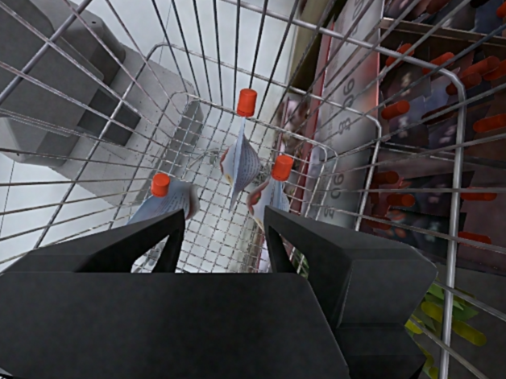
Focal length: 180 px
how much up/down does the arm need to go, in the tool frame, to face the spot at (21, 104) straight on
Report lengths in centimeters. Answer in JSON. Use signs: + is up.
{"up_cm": 7.2}
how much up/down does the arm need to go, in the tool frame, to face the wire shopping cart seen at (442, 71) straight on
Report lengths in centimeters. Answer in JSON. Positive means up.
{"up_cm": 9.1}
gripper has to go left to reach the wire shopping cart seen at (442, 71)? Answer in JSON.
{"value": false}
